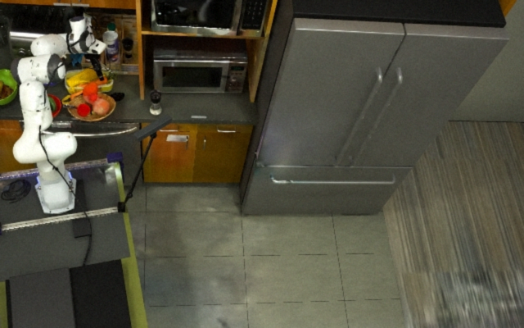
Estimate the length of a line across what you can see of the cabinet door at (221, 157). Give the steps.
True size ≈ 30.0 cm
Edges: (195, 156), (245, 158)
Size in the image = √((245 - 195)² + (158 - 156)²) = 50 px
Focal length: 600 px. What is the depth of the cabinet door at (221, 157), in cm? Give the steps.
Distance = focal length × true size / size in the image = 600 × 30.0 / 50 = 360.0 cm
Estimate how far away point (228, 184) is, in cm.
394.4
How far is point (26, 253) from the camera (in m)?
2.652
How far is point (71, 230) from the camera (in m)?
2.738
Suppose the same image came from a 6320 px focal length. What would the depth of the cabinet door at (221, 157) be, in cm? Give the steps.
Distance = focal length × true size / size in the image = 6320 × 30.0 / 50 = 3792.0 cm
